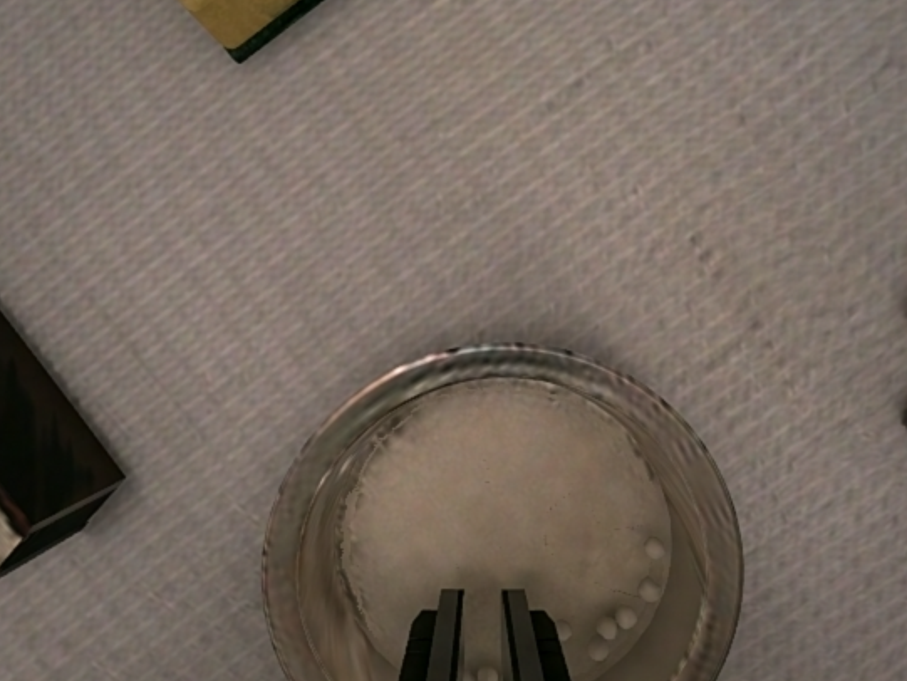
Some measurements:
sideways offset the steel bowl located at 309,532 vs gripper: 2.0 in left
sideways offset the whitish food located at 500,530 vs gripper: 0.2 in right
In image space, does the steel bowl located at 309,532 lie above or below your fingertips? Above
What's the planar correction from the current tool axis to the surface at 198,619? 4.2 in left and 1.0 in down
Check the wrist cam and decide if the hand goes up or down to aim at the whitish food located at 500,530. Up
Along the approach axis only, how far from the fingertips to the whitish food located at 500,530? Around 0.8 in
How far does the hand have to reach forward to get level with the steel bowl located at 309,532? Around 0.3 in
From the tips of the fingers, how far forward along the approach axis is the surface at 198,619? Around 1.6 in
